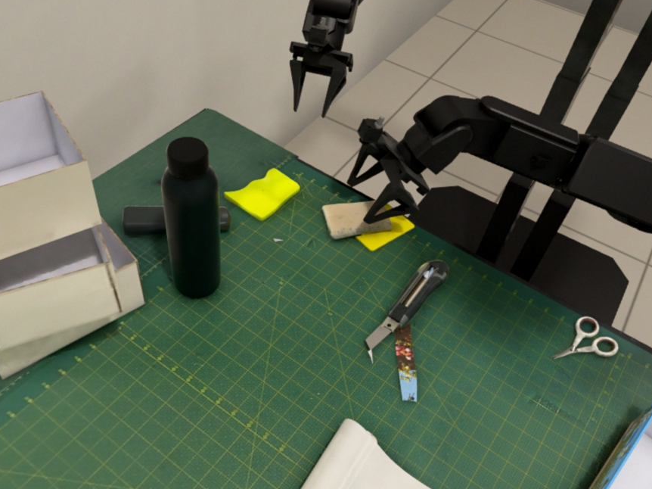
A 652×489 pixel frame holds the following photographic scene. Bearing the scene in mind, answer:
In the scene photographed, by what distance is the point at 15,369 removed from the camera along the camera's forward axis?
75.6cm

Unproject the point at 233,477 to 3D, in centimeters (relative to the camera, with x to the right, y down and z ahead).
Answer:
(-10.8, 27.2, 70.3)

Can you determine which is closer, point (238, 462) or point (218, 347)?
point (238, 462)

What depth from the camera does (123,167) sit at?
1.038 meters

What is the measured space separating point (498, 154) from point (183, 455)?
0.601 meters

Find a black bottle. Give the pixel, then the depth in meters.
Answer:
(199,242), 0.779 meters

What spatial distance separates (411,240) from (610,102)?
1.645 feet

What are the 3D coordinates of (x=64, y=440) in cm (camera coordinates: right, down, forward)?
(-31.1, 23.3, 70.9)

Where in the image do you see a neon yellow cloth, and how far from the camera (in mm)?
(260,194), 1022 mm

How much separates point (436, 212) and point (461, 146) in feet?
3.084

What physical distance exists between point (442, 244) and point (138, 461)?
0.564 meters

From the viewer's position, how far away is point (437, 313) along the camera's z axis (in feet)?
2.961

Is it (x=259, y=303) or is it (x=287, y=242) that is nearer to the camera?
(x=259, y=303)

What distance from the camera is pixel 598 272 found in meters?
1.723

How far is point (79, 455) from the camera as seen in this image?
699mm

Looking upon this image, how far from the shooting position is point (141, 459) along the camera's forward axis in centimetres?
70.4

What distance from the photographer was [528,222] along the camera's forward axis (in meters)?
1.832

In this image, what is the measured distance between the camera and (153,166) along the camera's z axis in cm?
104.7

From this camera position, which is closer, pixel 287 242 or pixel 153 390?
pixel 153 390

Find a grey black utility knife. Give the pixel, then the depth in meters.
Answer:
[436,275], 0.920 meters
